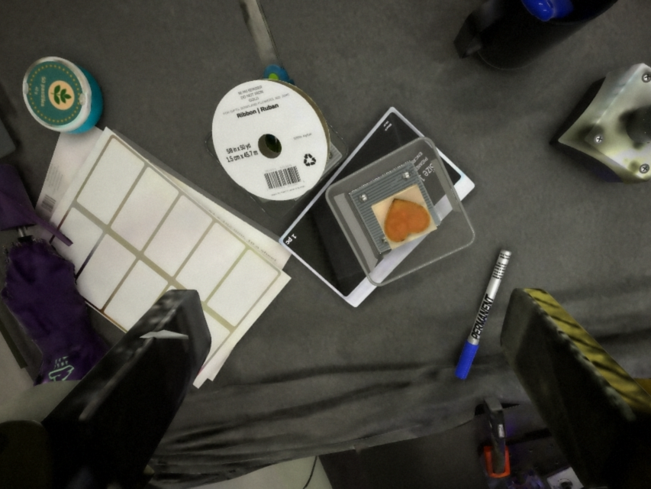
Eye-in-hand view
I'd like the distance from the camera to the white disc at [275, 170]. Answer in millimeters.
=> 275
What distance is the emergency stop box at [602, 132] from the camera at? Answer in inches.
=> 9.6
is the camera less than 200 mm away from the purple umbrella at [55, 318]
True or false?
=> False.
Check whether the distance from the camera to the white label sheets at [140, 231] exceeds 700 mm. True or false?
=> False.
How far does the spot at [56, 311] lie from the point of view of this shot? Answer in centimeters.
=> 40.3
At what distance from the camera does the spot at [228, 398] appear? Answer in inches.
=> 17.2
